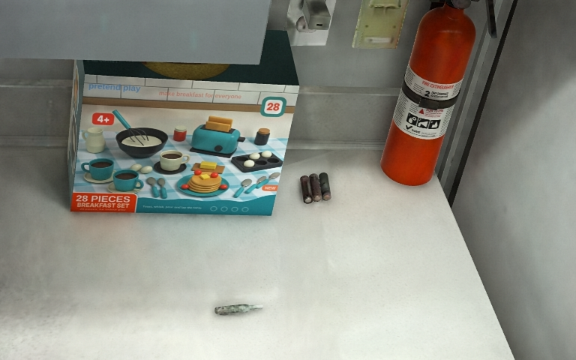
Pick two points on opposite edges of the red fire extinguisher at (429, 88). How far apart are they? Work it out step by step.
Actual size ≈ 8.4 cm
Opposite edges: (402, 81), (458, 97)
Apparent size = √((458 - 402)² + (97 - 81)²) = 58 px
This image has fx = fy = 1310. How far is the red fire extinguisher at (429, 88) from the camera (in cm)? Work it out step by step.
Distance from the camera = focal length × actual size / apparent size = 1310 × 8.4 / 58 = 189.7 cm
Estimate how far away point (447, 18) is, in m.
1.818
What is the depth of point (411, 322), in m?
1.758
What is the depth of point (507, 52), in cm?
191.3
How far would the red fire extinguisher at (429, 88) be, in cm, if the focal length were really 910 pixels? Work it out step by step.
Distance from the camera = focal length × actual size / apparent size = 910 × 8.4 / 58 = 131.8 cm
